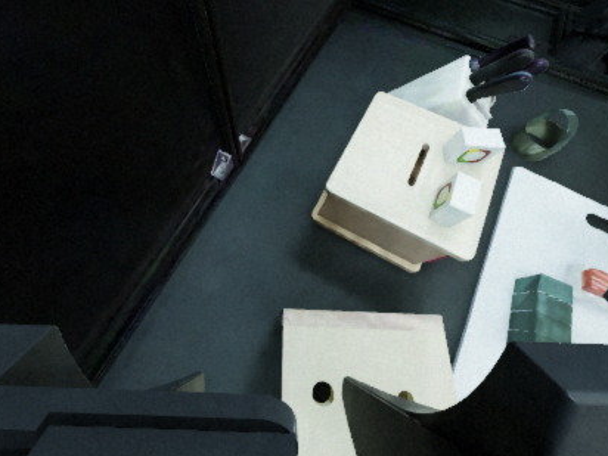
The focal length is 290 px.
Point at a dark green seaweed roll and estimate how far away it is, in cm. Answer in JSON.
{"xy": [536, 282], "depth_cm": 32.1}
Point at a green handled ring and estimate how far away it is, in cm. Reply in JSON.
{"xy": [518, 137], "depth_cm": 42.9}
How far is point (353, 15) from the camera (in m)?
0.570
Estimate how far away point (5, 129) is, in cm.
14.4
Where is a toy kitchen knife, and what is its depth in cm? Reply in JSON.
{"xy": [515, 64], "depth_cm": 29.4}
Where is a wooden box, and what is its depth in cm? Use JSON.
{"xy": [394, 164], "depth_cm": 30.1}
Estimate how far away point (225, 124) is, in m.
0.314
